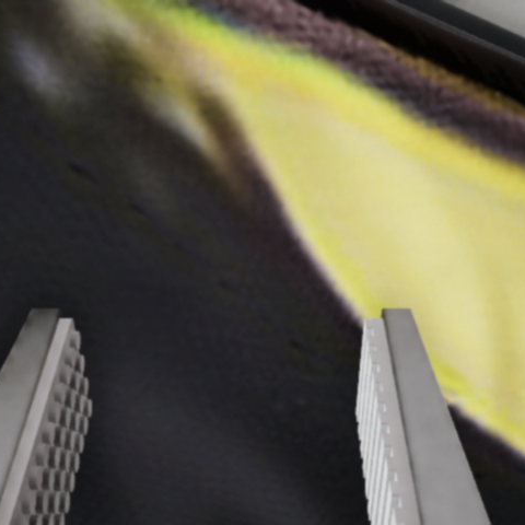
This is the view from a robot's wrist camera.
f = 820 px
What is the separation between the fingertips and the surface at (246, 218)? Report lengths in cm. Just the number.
2.7

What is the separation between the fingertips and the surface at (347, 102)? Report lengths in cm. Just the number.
5.4

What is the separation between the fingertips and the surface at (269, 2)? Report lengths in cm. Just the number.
6.7

